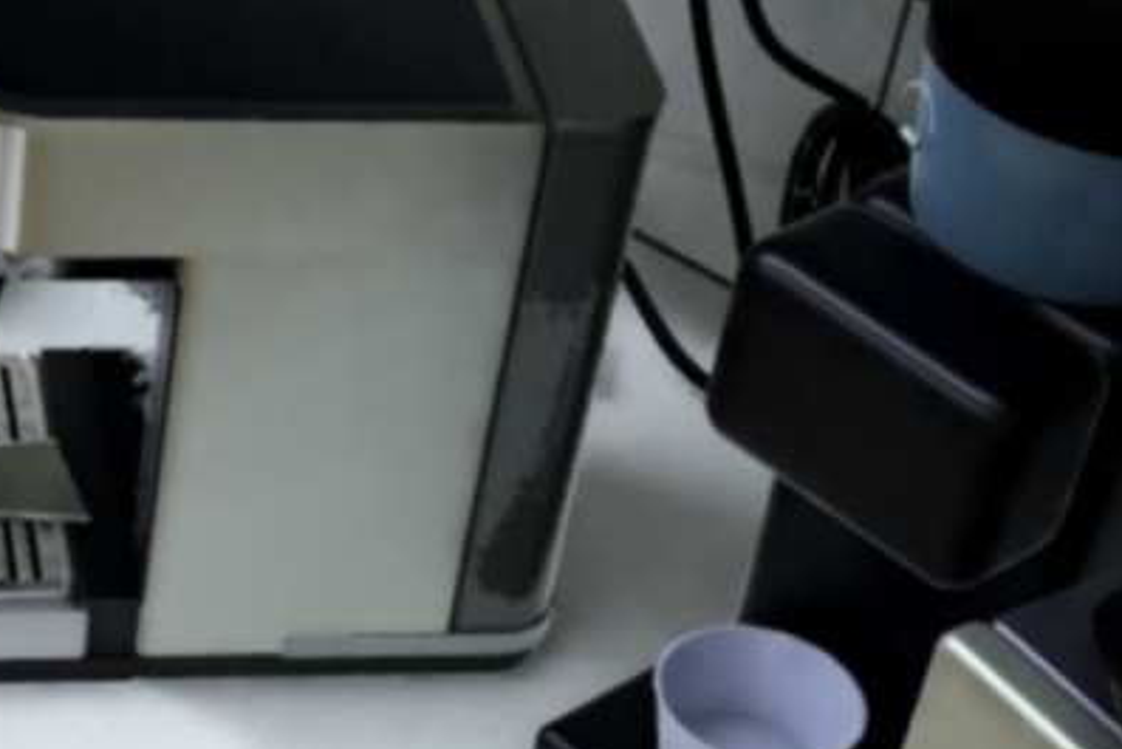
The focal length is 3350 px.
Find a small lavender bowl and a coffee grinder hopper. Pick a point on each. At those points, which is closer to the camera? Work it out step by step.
Small lavender bowl: at (736, 685), depth ≈ 144.0 cm
Coffee grinder hopper: at (1064, 15), depth ≈ 129.7 cm
Comparison: 129.7 < 144.0
Closer: coffee grinder hopper
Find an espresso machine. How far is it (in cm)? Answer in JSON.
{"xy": [382, 193], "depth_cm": 131.9}
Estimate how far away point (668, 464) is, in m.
1.632
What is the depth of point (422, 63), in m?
1.330
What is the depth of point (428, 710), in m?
1.479
